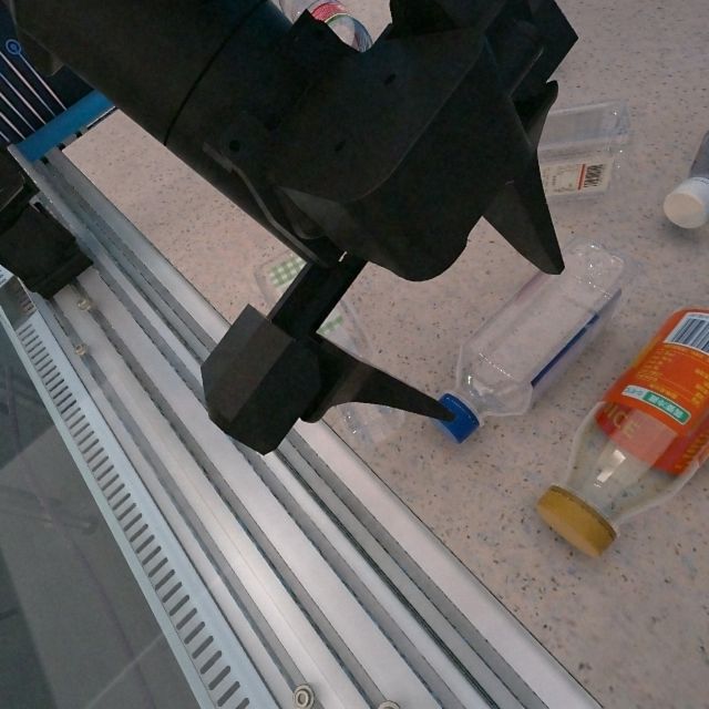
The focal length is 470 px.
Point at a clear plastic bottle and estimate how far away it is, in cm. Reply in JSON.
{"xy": [526, 345], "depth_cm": 28.3}
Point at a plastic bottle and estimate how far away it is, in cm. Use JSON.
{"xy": [639, 429], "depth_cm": 24.0}
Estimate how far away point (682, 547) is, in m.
0.260
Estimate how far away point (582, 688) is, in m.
0.251
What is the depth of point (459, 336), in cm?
35.6
